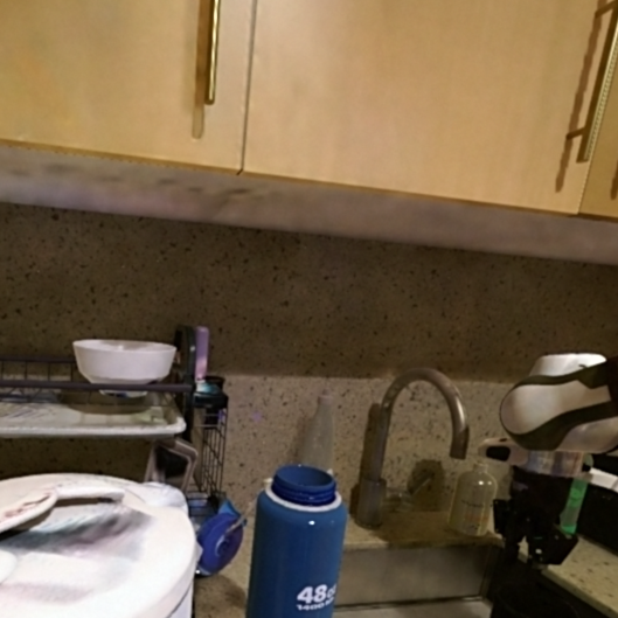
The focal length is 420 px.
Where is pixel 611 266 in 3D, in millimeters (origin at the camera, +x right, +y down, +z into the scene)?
(632, -58, 1188)

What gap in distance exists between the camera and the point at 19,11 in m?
0.413

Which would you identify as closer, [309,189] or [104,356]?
[104,356]

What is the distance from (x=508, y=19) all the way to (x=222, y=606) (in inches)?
32.47

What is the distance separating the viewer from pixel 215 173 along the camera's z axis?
520 millimetres

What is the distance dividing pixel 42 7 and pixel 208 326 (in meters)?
0.494

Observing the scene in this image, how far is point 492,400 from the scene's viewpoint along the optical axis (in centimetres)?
107.8

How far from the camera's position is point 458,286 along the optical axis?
102.5 centimetres

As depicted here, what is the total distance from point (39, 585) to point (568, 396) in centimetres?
59.0

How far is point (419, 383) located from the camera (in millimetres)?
997

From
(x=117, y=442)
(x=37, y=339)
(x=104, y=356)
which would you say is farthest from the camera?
(x=117, y=442)

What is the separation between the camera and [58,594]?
0.207 metres

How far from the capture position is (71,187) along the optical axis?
570 millimetres

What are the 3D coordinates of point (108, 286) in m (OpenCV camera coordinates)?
(-0.369, -0.041, 0.718)

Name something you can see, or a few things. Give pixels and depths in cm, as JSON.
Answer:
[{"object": "soap pump bottle", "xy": [473, 498], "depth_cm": 93.0}, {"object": "dish rack", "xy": [124, 421], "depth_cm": 56.5}, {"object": "blue water bottle", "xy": [294, 519], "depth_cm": 36.7}]

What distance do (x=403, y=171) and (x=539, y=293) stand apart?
2.158 ft

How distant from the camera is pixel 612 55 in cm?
65.8

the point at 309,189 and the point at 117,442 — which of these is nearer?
the point at 309,189
